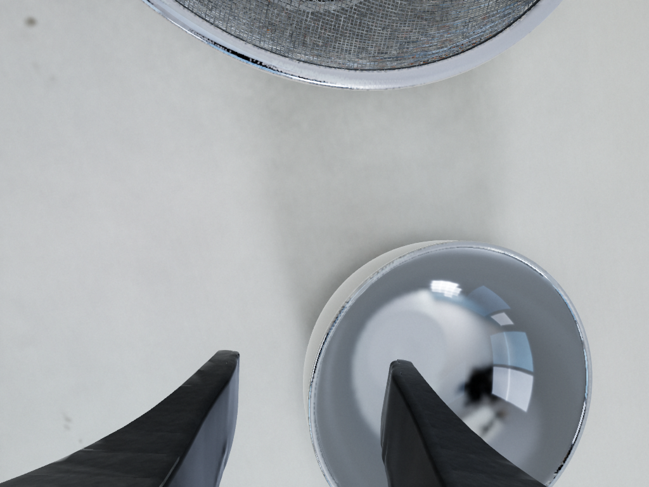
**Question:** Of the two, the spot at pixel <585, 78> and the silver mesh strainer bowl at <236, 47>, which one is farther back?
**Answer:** the spot at pixel <585, 78>

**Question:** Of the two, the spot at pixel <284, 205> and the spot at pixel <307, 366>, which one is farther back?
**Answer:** the spot at pixel <284, 205>

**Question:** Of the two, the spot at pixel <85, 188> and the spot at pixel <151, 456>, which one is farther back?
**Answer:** the spot at pixel <85, 188>

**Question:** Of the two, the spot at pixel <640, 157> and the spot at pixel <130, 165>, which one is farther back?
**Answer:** the spot at pixel <640, 157>

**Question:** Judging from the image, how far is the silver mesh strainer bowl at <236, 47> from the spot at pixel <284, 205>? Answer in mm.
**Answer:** 95 mm

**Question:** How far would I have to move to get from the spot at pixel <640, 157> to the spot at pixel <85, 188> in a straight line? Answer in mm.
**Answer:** 308 mm

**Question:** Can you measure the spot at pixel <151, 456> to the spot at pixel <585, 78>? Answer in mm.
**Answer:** 286 mm

